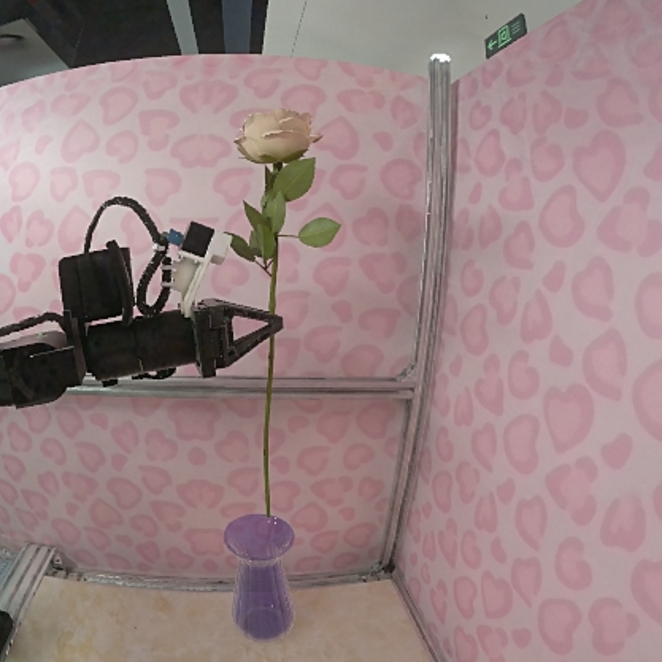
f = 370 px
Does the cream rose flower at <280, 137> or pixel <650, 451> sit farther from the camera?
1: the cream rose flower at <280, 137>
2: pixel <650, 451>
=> 1
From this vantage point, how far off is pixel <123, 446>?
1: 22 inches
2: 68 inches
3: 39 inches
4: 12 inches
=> 1
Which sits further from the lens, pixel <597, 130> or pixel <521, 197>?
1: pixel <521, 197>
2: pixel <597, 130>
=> 1
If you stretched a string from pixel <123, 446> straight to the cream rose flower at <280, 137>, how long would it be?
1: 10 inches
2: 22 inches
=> 2
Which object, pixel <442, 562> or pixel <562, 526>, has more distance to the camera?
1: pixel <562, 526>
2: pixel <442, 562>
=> 2
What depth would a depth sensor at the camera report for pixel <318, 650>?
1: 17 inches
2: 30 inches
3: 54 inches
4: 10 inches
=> 1
